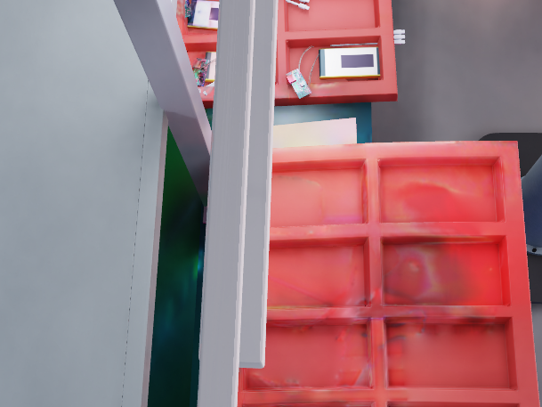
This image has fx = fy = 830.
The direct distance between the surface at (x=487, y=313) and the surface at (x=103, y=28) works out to 600 mm.
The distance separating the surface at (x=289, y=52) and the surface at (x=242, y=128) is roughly 1053 mm.
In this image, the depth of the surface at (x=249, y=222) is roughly 535 mm.
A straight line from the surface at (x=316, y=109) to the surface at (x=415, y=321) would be 518 mm long.
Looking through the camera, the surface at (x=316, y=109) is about 1469 mm away.
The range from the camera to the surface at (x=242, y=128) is 473 mm.
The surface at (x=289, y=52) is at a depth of 1500 mm.
